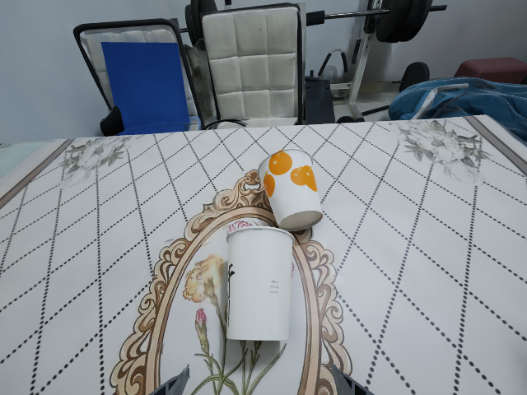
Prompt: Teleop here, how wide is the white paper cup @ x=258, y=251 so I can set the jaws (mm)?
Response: roughly 57 millimeters

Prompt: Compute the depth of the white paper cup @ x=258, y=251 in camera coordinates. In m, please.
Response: About 0.183 meters from the camera.

